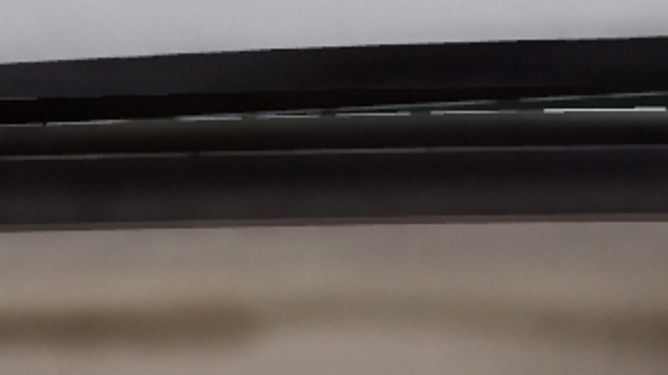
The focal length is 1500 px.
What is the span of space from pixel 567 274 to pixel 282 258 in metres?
0.026

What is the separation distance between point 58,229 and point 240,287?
0.058ft

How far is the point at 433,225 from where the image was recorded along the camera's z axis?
0.454 feet

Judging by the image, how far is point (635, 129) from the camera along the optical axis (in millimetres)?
147

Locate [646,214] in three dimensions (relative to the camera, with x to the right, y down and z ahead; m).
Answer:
(0.029, 0.002, 0.141)

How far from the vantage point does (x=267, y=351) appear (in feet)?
0.466

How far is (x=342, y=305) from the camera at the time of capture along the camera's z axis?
14.1 cm

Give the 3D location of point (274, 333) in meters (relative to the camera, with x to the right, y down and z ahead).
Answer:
(-0.006, 0.014, 0.141)

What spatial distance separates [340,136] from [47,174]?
2.9 cm

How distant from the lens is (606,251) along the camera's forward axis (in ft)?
0.460

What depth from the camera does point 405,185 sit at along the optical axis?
0.139 m

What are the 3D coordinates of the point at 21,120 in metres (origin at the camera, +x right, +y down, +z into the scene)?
(-0.032, -0.007, 0.154)

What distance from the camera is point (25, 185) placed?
137 millimetres

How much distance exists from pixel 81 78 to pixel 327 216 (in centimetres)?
3.4

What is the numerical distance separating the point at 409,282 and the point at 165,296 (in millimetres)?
23

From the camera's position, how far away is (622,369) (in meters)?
0.144

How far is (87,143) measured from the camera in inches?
5.66
